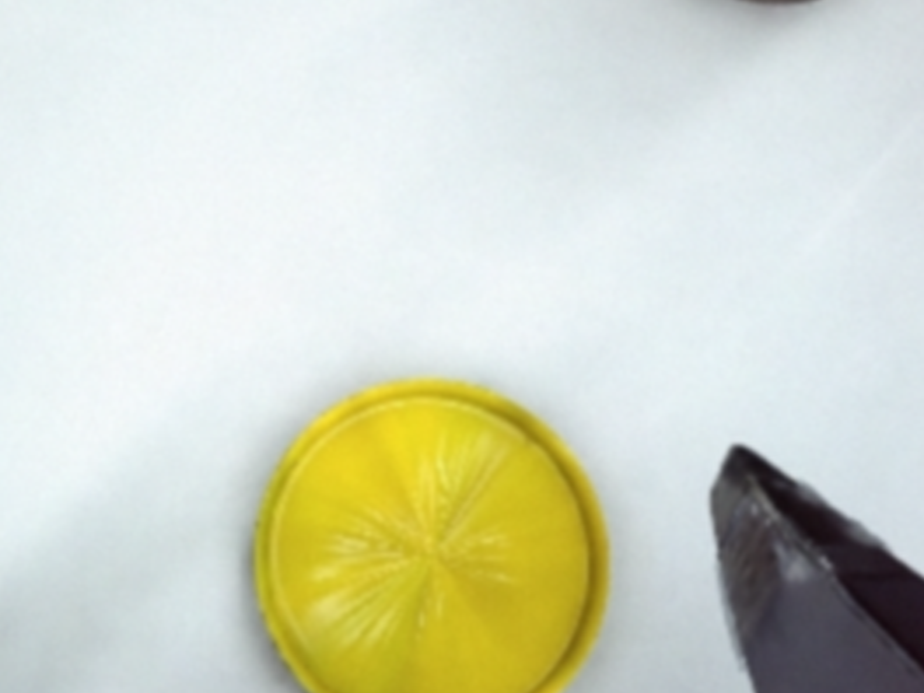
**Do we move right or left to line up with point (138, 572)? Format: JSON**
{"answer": "left"}

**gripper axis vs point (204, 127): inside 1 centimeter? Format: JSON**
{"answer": false}

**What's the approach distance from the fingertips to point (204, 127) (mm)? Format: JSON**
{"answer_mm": 118}

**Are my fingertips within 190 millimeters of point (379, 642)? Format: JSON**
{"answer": true}

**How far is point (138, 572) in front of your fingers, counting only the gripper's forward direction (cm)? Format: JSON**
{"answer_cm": 3.6}

